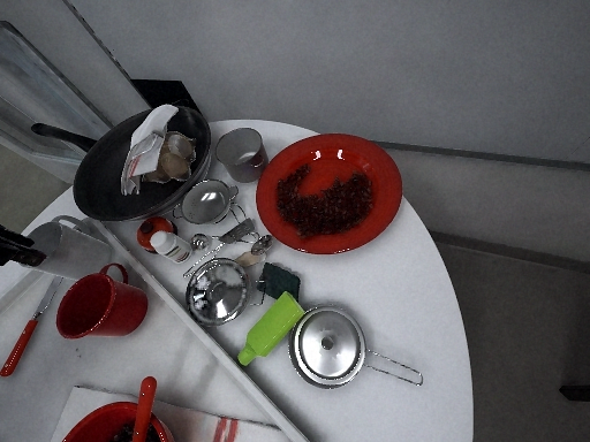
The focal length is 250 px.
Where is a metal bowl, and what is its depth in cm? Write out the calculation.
Pixel: (207, 193)
Edge pixels: (197, 224), (213, 179)
Apparent size = √((213 − 197)² + (224 − 179)²) = 48 px
Real size ≈ 9.2 cm
Depth = focal length × real size / apparent size = 250 × 9.2 / 48 = 47.9 cm
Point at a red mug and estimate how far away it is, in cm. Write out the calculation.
Pixel: (87, 309)
Edge pixels: (83, 277), (114, 337)
Apparent size = √((114 − 83)² + (337 − 277)²) = 68 px
Real size ≈ 10.3 cm
Depth = focal length × real size / apparent size = 250 × 10.3 / 68 = 37.9 cm
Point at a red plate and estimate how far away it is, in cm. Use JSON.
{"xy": [318, 149], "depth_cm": 50.0}
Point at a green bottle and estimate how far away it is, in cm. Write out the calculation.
Pixel: (280, 326)
Edge pixels: (241, 362), (296, 300)
Apparent size = √((296 − 241)² + (362 − 300)²) = 83 px
Real size ≈ 11.4 cm
Depth = focal length × real size / apparent size = 250 × 11.4 / 83 = 34.3 cm
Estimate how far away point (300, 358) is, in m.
0.32
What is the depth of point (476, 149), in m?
0.62
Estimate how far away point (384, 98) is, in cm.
57.8
